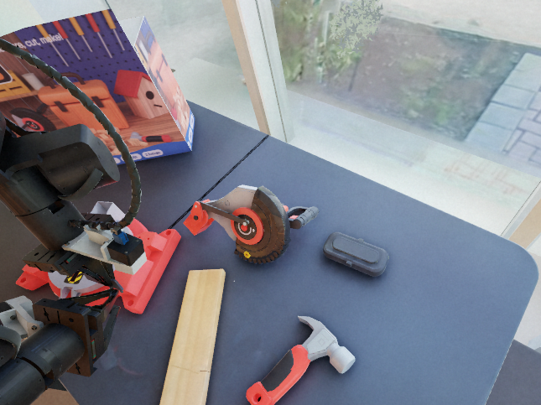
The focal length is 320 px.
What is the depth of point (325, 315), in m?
0.51
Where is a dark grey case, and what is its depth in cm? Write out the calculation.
Position in the image: (370, 263)
Edge pixels: (326, 240), (386, 265)
Size in the image = √((386 - 326)² + (265 - 240)²) = 65 px
Physical size ≈ 11.1 cm
Depth = focal length × physical size / size in the image = 320 × 11.1 / 65 = 54.6 cm
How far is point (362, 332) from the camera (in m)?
0.49
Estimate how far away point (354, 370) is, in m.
0.46
